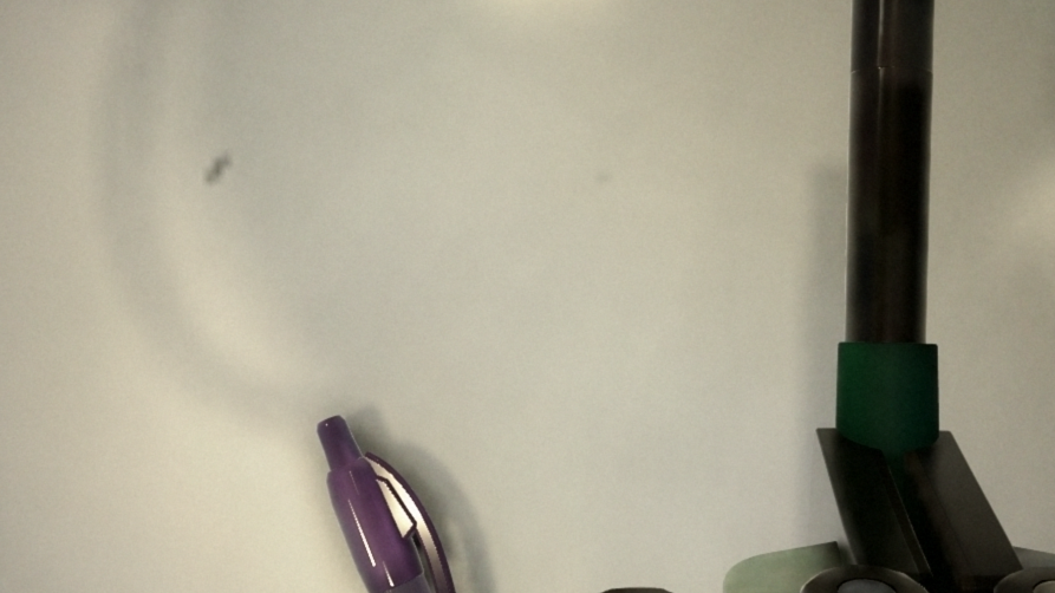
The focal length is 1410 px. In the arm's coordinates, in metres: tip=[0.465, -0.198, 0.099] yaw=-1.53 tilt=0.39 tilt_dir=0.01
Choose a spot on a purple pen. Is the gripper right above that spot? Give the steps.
Purple pen: pixel (370, 495)
Going straight down, the gripper lands at: (784, 482)
Gap right in the picture ≈ -0.074 m
Gap up in the picture ≈ -0.002 m
Picture right, in the arm's axes = (cos(yaw), sin(yaw)) = (cos(-1.53), sin(-1.53)) = (0.041, -0.999)
Picture up, in the arm's axes = (-sin(yaw), cos(yaw)) = (0.999, 0.041)
Move = gap right × picture right + gap up × picture up = -0.074 × (0.041, -0.999) + (-0.002) × (0.999, 0.041) = (-0.005, 0.074) m
New position = tip + move = (0.465, -0.198) + (-0.005, 0.074) = (0.460, -0.124) m
Distance to move = √((-0.005)² + 0.074²) = 0.074 m
Lined up (within 0.02 m)? 0.074 ≥ 0.02, so no
